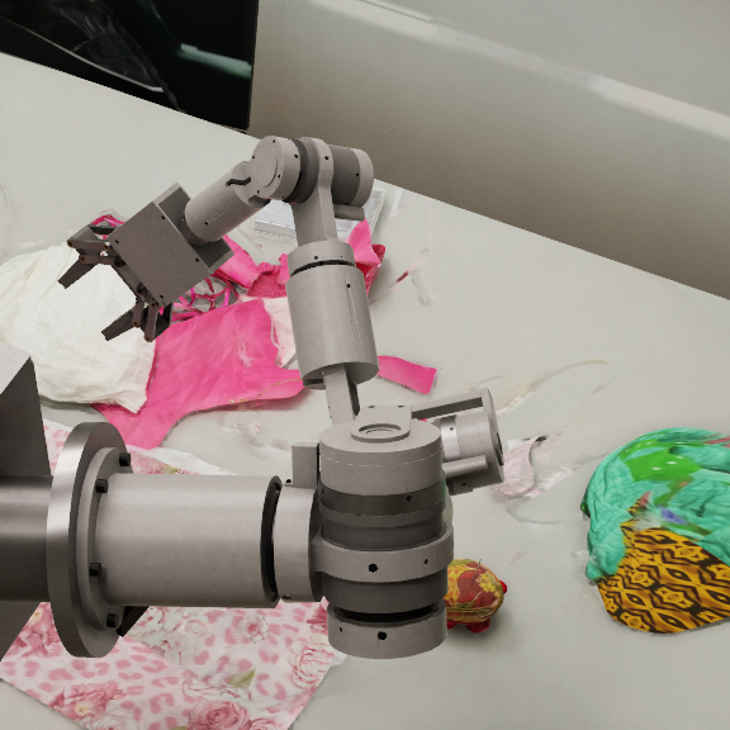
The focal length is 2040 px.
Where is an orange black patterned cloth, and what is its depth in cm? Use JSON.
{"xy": [643, 589], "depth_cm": 216.8}
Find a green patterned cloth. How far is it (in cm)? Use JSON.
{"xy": [717, 482], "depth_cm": 224.4}
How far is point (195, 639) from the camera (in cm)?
210.7
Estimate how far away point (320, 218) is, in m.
1.859
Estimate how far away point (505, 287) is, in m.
2.470
